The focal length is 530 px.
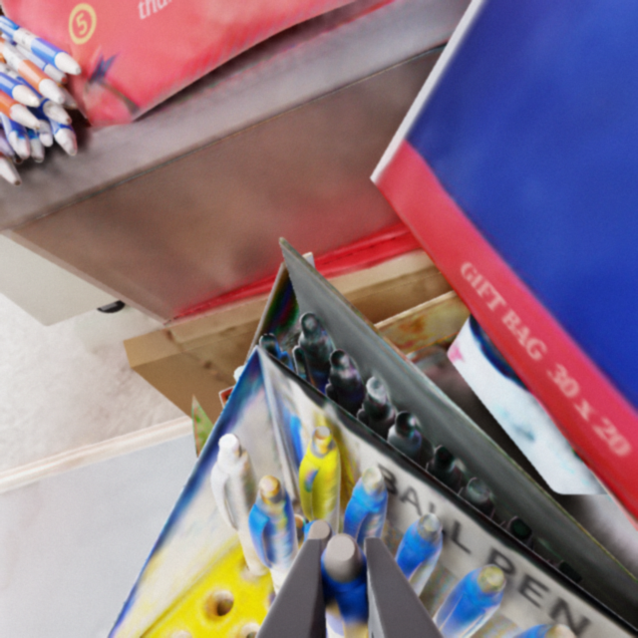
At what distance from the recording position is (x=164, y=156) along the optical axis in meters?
0.294

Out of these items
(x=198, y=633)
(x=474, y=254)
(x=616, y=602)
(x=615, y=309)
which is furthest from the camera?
(x=474, y=254)

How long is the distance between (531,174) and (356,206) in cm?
20.8

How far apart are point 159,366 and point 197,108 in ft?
0.763

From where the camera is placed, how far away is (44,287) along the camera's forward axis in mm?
701

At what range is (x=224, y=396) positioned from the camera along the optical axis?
0.983 ft

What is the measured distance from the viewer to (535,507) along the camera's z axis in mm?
114

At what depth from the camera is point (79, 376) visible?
0.870m

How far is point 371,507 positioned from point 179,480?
64.8 cm

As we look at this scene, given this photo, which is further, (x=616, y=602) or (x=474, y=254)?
(x=474, y=254)

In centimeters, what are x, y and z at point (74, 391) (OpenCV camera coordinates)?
(-39.4, 11.6, 85.6)

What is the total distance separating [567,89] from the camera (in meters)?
0.186

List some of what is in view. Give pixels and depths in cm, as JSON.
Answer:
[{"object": "orange white pen", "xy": [43, 79], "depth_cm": 27.4}, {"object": "blue white pen", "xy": [275, 517], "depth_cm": 12.9}]

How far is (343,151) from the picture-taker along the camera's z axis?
339 mm

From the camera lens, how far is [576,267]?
0.577 feet

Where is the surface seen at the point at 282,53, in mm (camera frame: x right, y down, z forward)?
(-19, -136, 272)

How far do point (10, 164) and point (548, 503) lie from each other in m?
0.285

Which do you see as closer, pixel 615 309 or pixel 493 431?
pixel 615 309
